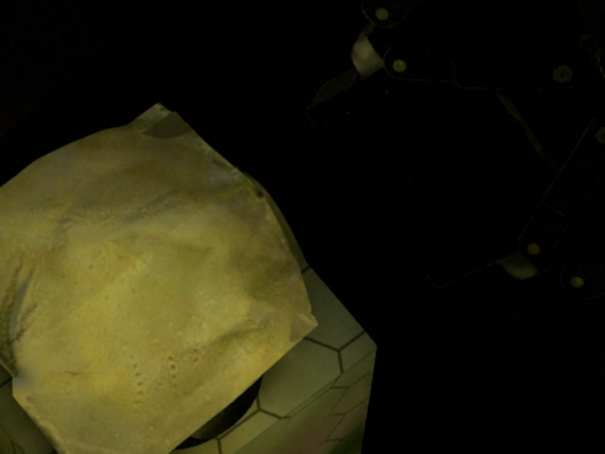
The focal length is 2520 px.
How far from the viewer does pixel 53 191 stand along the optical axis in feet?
2.701

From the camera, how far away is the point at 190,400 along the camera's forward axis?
0.795 m

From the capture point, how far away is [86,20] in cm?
128.3

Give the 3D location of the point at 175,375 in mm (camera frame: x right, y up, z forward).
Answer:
(-40, -47, 800)

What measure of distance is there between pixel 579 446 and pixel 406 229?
0.108m

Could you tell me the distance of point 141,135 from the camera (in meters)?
0.845

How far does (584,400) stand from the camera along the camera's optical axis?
37.32 inches

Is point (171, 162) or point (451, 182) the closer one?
point (171, 162)

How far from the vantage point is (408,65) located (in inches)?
33.29

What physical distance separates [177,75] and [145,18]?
0.093 feet

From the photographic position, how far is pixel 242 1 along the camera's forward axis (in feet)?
3.319

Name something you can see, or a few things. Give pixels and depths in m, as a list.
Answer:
- crumpled tissue (82, 279): 0.806 m

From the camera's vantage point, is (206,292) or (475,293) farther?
(475,293)

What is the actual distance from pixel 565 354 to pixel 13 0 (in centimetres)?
37.4

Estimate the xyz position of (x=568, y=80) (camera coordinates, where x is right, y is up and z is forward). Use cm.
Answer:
(8.7, 4.8, 82.6)

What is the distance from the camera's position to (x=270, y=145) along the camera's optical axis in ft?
3.238

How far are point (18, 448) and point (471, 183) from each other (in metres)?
0.249

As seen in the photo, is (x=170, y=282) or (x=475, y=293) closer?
(x=170, y=282)
